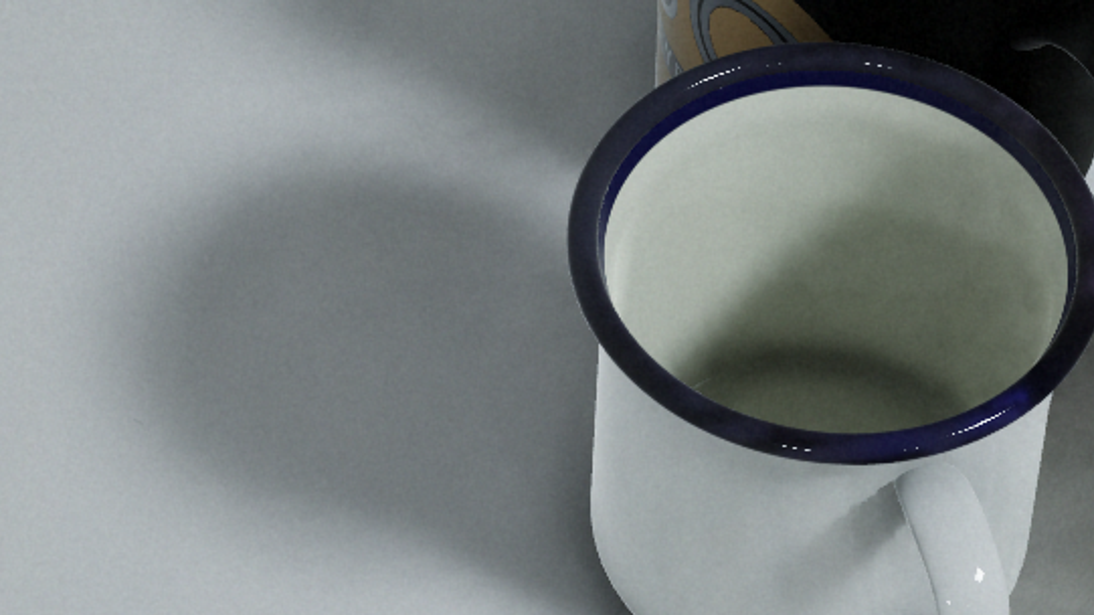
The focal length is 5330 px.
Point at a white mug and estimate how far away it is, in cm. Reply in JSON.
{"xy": [789, 464], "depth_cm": 90.3}
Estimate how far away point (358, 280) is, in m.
1.01
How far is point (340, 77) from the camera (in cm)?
104.3
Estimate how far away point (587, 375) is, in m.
1.00
